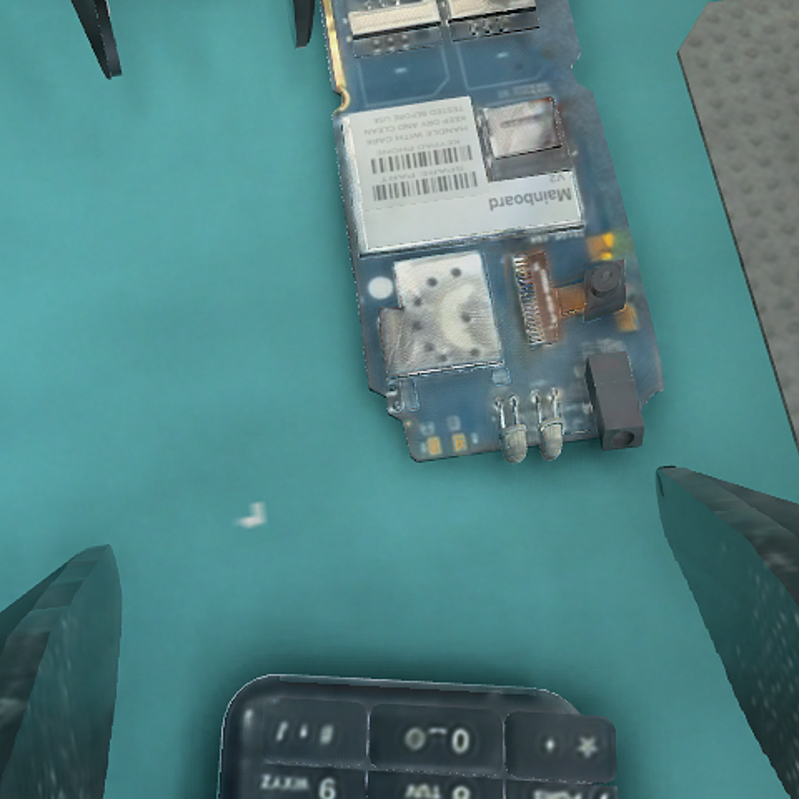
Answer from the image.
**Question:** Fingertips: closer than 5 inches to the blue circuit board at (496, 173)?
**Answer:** yes

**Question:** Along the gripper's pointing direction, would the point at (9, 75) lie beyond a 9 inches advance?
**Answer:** no

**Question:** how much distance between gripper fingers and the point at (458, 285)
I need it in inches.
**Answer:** Roughly 3.3 inches.

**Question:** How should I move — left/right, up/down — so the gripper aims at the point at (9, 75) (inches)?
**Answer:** 2.6 inches to the left and 1.7 inches up should do it.

